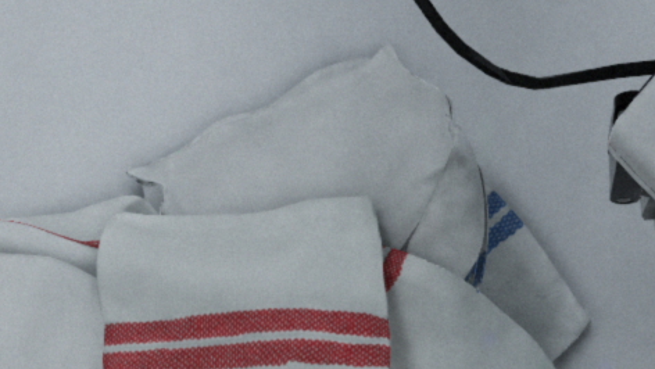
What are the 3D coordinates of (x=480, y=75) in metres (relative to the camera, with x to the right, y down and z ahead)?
(0.085, -0.061, 0.666)

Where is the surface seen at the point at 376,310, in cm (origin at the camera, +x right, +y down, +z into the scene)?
(2.1, 5.4, 52.1)

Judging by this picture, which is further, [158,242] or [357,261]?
[158,242]

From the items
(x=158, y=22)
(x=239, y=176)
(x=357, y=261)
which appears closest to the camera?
(x=357, y=261)

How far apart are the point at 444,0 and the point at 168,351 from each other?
0.264 m

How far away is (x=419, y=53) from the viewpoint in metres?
0.669

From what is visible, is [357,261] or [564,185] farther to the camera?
[564,185]

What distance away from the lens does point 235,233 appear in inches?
22.56

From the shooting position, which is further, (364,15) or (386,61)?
(364,15)

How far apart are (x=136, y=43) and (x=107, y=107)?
40mm

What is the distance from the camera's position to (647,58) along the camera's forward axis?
672 millimetres

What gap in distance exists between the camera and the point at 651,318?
2.048 feet

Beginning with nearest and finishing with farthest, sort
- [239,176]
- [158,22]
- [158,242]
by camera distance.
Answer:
[158,242] → [239,176] → [158,22]

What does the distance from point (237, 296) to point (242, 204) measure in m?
0.087

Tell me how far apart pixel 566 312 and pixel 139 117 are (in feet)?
0.820

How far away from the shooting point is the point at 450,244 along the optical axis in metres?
0.543

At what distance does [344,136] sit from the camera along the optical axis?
0.612 m

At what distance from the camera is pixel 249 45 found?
0.668m

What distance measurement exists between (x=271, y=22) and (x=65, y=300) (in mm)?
202

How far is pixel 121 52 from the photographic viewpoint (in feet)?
2.183

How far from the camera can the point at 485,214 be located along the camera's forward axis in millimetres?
549

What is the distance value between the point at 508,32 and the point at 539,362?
7.99 inches

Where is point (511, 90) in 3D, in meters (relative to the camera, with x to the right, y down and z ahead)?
(0.102, -0.052, 0.664)
